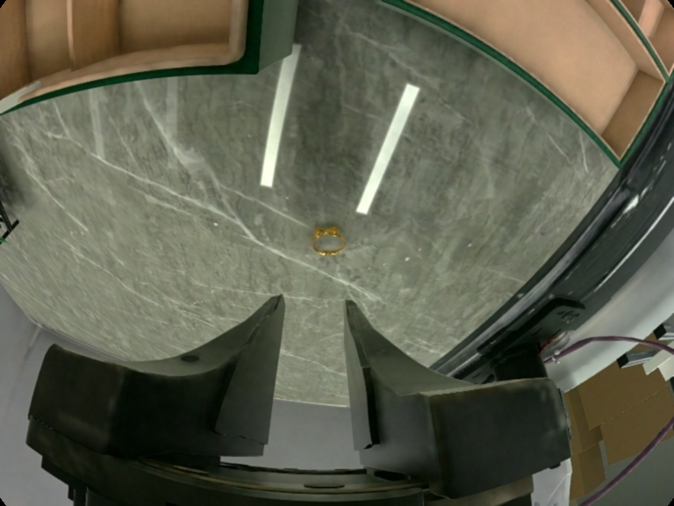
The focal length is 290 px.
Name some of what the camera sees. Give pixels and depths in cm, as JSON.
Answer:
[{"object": "gold ring", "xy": [318, 234], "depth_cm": 16.6}]

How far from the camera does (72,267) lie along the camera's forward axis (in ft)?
0.670

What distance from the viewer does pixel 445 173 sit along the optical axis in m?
0.142

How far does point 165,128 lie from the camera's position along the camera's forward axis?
0.122m

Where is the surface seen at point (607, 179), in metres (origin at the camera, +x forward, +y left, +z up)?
(0.132, -0.188, 0.051)

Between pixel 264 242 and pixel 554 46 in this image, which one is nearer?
pixel 554 46

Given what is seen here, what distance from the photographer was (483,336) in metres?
0.297

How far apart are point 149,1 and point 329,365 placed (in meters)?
0.347

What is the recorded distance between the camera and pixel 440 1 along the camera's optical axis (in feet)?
0.262

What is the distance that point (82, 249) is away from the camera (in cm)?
18.6

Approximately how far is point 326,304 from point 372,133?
14.0 cm

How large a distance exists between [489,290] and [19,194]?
425mm

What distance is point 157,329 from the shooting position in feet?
0.903

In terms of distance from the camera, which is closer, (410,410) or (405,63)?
(410,410)

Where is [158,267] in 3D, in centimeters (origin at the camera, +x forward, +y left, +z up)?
(19.9, 14.3, -1.2)

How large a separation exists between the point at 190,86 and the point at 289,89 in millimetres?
49

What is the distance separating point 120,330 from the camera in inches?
11.41

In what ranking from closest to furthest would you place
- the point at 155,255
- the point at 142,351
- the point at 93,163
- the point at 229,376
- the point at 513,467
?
the point at 513,467, the point at 229,376, the point at 93,163, the point at 155,255, the point at 142,351
